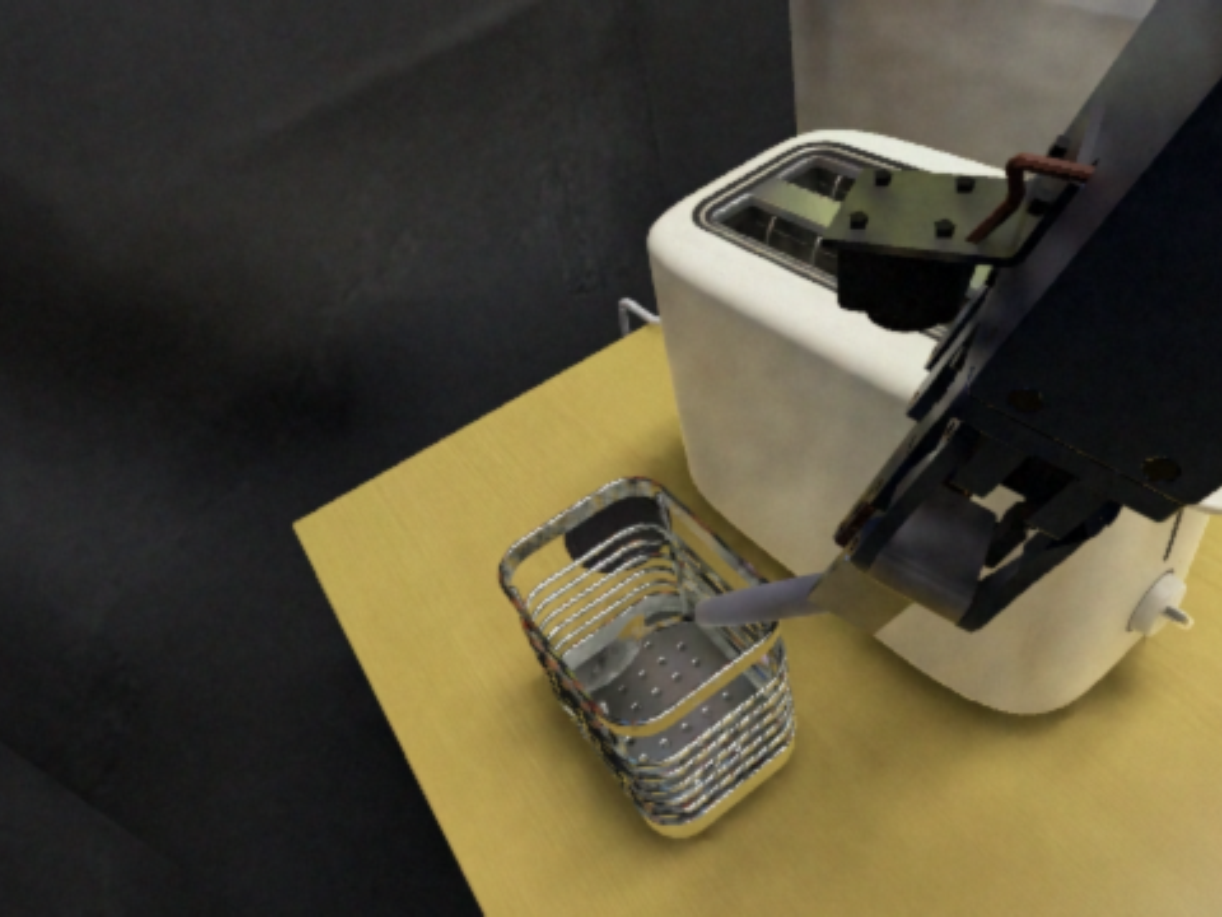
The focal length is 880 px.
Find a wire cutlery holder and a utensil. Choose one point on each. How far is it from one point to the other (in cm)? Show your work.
Wire cutlery holder: at (721, 704), depth ≈ 38.3 cm
Utensil: at (729, 612), depth ≈ 30.0 cm
Gap in the image plane ≈ 5.5 cm
Depth gap = 38.3 - 30.0 = 8.3 cm
Total distance = sqrt(gap in the image plane^2 + depth gap^2) = sqrt(5.5^2 + 8.3^2) = 10.0 cm
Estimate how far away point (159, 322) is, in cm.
48.3
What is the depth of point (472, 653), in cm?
44.2
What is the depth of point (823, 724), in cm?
38.0
